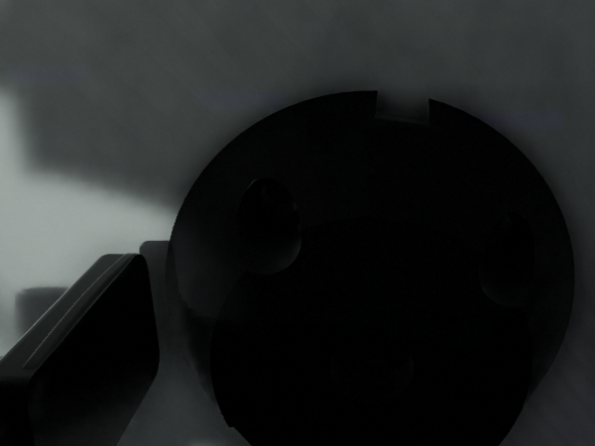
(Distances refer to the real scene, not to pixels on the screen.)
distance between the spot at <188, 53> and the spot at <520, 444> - 9.5 centimetres.
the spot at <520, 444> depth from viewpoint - 12.7 centimetres.
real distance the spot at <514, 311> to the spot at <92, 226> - 7.3 centimetres.
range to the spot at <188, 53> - 10.8 centimetres.
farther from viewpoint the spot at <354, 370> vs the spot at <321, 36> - The spot at <354, 370>.
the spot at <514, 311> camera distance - 9.1 centimetres.
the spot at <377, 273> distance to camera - 9.1 centimetres.
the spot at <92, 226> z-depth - 12.0 centimetres.
